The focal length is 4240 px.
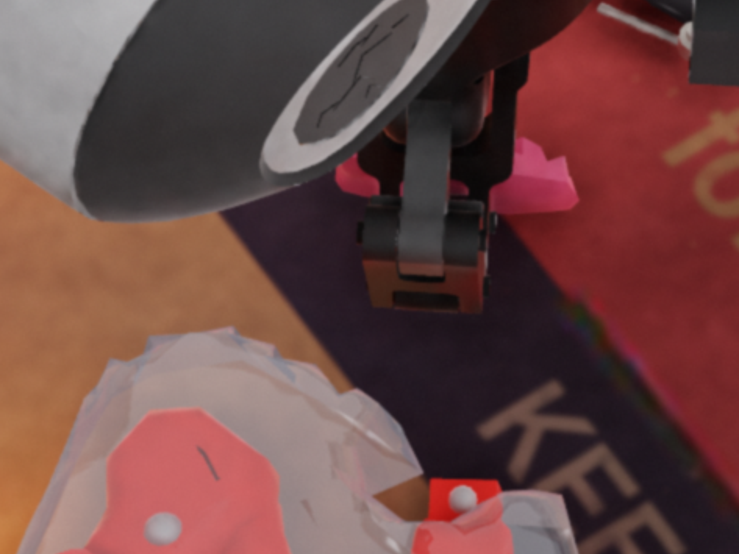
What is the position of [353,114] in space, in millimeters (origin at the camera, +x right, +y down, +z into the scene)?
(-3, -28, 722)

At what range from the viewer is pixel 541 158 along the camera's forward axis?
974mm

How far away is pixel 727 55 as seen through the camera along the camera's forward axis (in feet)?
2.718

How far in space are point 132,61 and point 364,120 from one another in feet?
0.207

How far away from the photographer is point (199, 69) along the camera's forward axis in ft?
2.228

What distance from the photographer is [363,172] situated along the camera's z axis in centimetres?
96.2

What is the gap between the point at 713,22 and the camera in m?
0.819

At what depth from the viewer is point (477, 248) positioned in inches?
34.52

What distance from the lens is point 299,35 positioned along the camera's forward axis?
682 millimetres

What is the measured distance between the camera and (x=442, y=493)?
939mm

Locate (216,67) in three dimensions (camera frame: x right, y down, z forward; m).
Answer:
(-0.025, -0.034, 0.680)

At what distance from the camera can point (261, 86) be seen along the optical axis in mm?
685

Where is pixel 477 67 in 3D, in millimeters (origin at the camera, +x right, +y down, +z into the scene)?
(22, -43, 864)

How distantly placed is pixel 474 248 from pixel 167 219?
0.167 m
